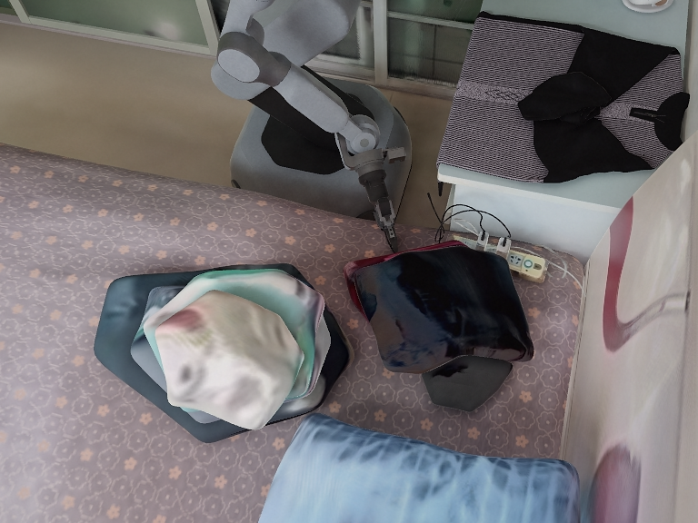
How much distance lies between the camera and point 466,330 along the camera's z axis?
1534mm

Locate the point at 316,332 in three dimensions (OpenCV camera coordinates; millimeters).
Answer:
(-65, 145, 1485)

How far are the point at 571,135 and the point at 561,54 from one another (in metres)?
0.255

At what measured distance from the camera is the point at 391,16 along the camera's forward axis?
7.776ft

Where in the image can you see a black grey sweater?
(522, 117)

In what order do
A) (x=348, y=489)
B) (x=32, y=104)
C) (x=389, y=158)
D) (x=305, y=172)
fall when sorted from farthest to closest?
(x=32, y=104) → (x=305, y=172) → (x=389, y=158) → (x=348, y=489)

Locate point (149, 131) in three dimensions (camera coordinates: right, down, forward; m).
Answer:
(-0.711, -0.465, 2.612)

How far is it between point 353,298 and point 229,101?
4.240 ft

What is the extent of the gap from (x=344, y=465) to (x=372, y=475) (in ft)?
0.182

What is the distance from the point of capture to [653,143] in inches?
63.49

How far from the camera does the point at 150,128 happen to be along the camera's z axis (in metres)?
2.618

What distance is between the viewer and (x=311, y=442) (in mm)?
1386

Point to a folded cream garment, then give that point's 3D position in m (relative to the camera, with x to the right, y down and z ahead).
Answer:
(244, 371), at (-0.192, 0.204, 1.356)

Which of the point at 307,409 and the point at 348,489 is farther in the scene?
the point at 307,409

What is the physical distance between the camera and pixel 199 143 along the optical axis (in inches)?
101.34

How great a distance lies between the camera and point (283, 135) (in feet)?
7.175

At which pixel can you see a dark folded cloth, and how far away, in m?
[428,302], 1.579 m

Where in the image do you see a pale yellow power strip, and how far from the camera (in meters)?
(520,264), 1.681 meters

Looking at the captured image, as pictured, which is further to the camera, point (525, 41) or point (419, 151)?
point (419, 151)

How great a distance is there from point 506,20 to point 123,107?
1486 millimetres

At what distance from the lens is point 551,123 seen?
1.649 metres
